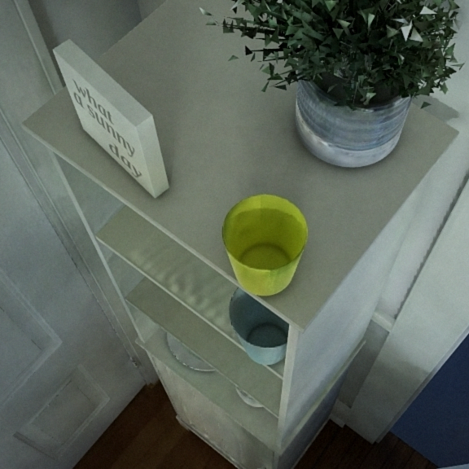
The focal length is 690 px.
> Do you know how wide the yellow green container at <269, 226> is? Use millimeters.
77
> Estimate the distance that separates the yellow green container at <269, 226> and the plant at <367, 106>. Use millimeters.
151
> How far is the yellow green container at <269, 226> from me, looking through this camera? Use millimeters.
681
